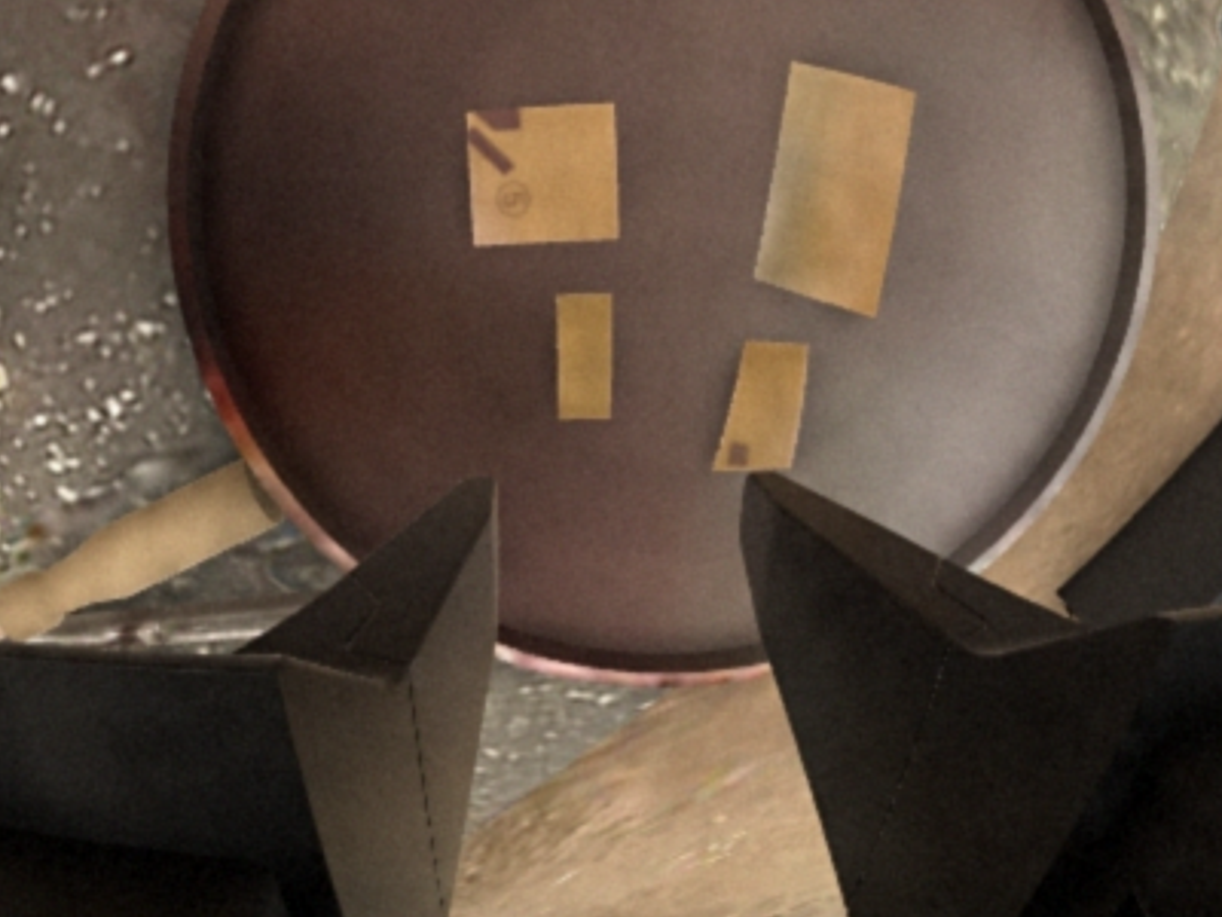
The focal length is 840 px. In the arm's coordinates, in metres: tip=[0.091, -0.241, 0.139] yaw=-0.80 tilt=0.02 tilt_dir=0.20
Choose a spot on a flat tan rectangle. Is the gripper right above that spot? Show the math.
Flat tan rectangle: pixel (832, 166)
Where the gripper would land: (585, 362)
Error right in the image: about 0.050 m
Error up in the image: about 0.041 m
Image right, in the arm's axes = (cos(yaw), sin(yaw)) = (cos(-0.80), sin(-0.80)) = (0.697, -0.717)
Image up, in the arm's axes = (-sin(yaw), cos(yaw)) = (0.717, 0.697)
Move = error right * image right + error up * image up = 0.050 * (0.697, -0.717) + 0.041 * (0.717, 0.697) = (0.064, -0.007) m
New position = tip + move = (0.091, -0.241) + (0.064, -0.007) = (0.155, -0.248) m
Length of the move = sqrt(0.064^2 + (-0.007)^2) = 0.064 m
Lined up (within 0.02 m)? 0.064 >= 0.02, so no
